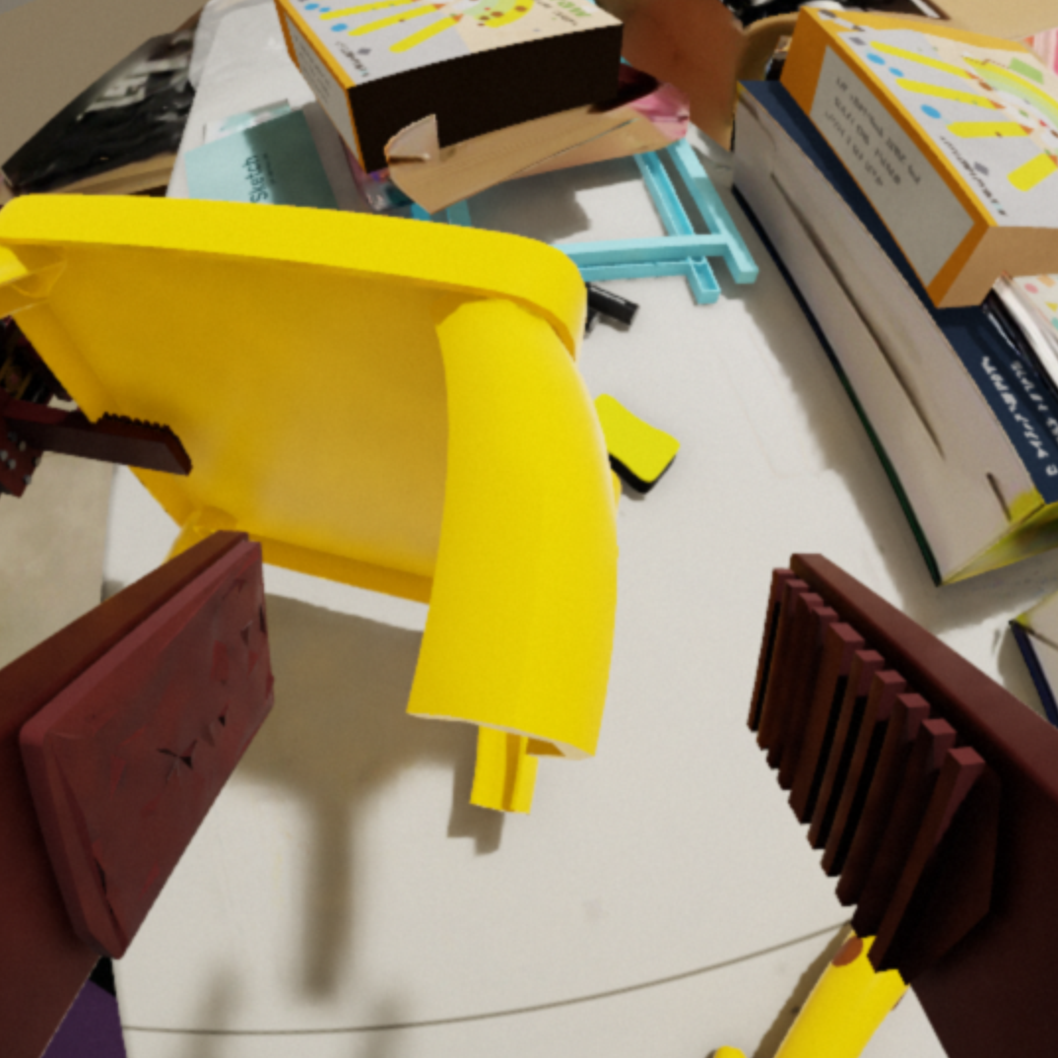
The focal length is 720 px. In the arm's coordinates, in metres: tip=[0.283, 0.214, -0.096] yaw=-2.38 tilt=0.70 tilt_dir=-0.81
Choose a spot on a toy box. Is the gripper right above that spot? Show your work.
Toy box: pixel (995, 154)
Spot straight below the gripper: (516, 649)
Offset right in the image ≈ 0.236 m
Offset up in the image ≈ 0.271 m
Image right, in the arm's axes = (cos(yaw), sin(yaw)) = (cos(-2.38), sin(-2.38)) = (-0.724, -0.690)
Image up, in the arm's axes = (-sin(yaw), cos(yaw)) = (0.690, -0.724)
Move = offset right × image right + offset up × image up = 0.236 × (-0.724, -0.690) + 0.271 × (0.690, -0.724) = (0.016, -0.359) m
Target = tip + move = (0.283, 0.214) + (0.016, -0.359) = (0.299, -0.145) m
Distance to move = √(0.016² + (-0.359)²) = 0.359 m
Lined up (within 0.02 m)? 0.359 ≥ 0.02, so no
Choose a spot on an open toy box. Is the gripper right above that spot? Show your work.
Open toy box: pixel (442, 36)
Spot straight below the gripper: (516, 649)
Offset right in the image ≈ -0.056 m
Offset up in the image ≈ 0.386 m
Image right, in the arm's axes = (cos(yaw), sin(yaw)) = (cos(-2.38), sin(-2.38)) = (-0.724, -0.690)
Image up, in the arm's axes = (-sin(yaw), cos(yaw)) = (0.690, -0.724)
Move = offset right × image right + offset up × image up = -0.056 × (-0.724, -0.690) + 0.386 × (0.690, -0.724) = (0.307, -0.241) m
Target = tip + move = (0.283, 0.214) + (0.307, -0.241) = (0.590, -0.027) m
Distance to move = √(0.307² + (-0.241)²) = 0.390 m
Lined up (within 0.02 m)? 0.390 ≥ 0.02, so no
